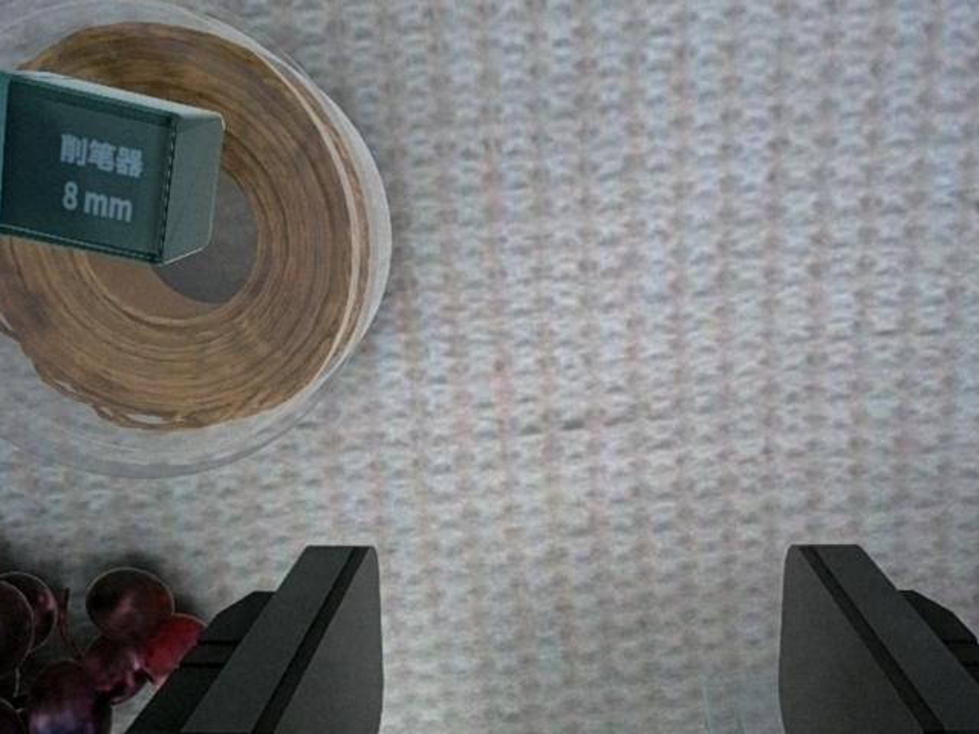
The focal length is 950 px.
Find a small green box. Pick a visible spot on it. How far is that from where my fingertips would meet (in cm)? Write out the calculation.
Where the fingertips would meet: at (582, 647), depth ≈ 10.0 cm
Small green box: at (72, 172), depth ≈ 14.0 cm
Ahead = object depth − fingertip depth = 14.0 − 10.0 = 4.0 cm
Right of the fingertips ≈ -7.4 cm
Down from the fingertips ≈ -5.8 cm
Distance = √(ahead² + right² + down²) = √(4.0² + (-7.4)² + (-5.8)²) = 10.2 cm
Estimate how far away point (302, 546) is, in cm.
25.2
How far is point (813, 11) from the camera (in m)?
0.22
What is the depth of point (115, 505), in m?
0.25
